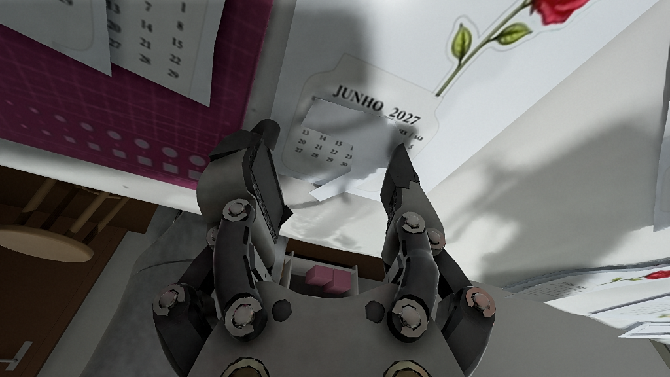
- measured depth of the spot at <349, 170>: 147 millimeters
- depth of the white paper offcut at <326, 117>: 112 millimeters
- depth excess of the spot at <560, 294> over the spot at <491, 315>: 244 millimeters
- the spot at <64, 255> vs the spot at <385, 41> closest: the spot at <385, 41>
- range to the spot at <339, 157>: 139 millimeters
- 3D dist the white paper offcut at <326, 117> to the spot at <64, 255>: 1621 millimeters
